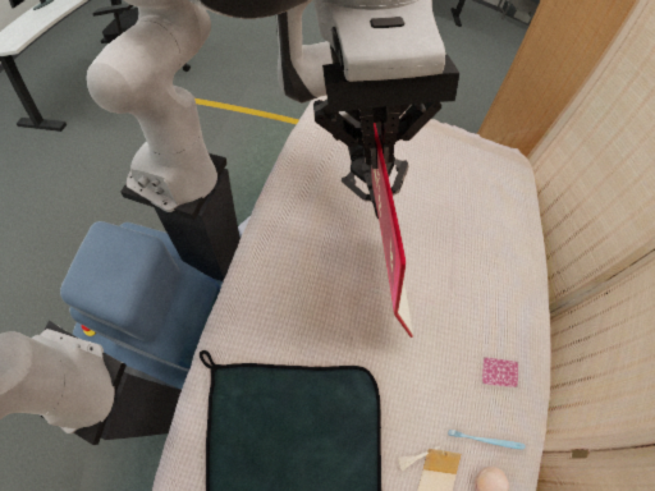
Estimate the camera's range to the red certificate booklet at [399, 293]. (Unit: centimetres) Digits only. 35
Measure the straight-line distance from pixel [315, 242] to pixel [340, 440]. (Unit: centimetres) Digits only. 39
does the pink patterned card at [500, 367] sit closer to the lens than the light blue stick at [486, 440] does No.
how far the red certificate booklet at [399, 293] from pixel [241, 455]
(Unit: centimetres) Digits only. 39
